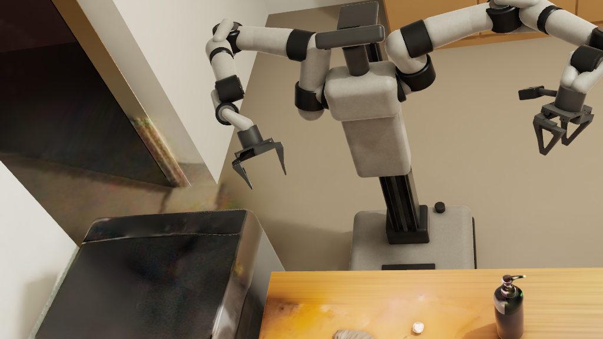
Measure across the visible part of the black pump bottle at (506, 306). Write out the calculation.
Actual span ≈ 6.1 cm
Edges: (494, 306), (523, 307)
Span in the image = √((523 − 494)² + (307 − 306)²) = 29 px
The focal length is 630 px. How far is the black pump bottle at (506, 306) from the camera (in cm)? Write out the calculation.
Depth = focal length × actual span / span in the image = 630 × 6.1 / 29 = 132.5 cm
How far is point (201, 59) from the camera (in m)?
3.13
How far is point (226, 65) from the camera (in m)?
1.62
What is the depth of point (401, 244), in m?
2.44
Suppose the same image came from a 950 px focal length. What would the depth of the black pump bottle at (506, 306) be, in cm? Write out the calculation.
Depth = focal length × actual span / span in the image = 950 × 6.1 / 29 = 199.8 cm
